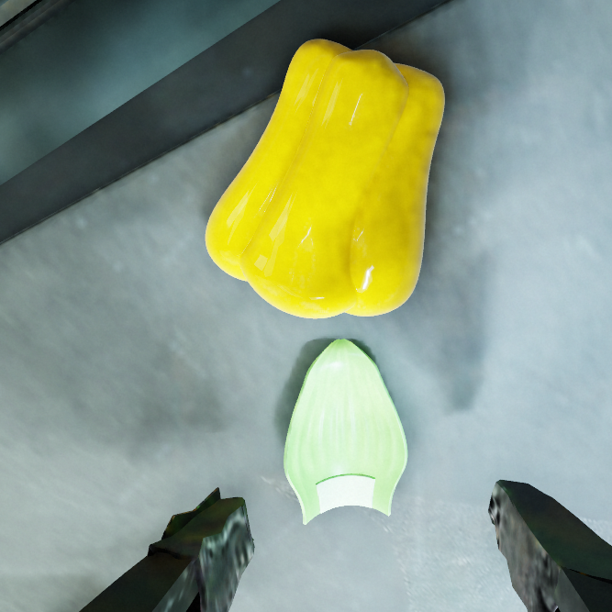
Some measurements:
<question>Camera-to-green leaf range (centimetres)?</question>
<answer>15.0</answer>
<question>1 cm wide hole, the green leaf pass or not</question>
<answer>no</answer>
